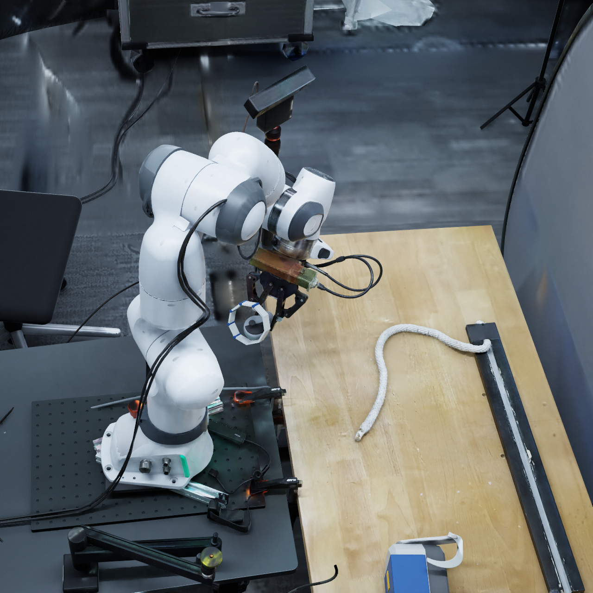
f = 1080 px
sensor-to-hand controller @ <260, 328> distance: 223 centimetres
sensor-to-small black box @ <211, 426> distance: 224 centimetres
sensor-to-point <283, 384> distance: 237 centimetres
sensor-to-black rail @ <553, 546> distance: 214 centimetres
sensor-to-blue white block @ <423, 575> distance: 198 centimetres
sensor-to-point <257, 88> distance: 232 centimetres
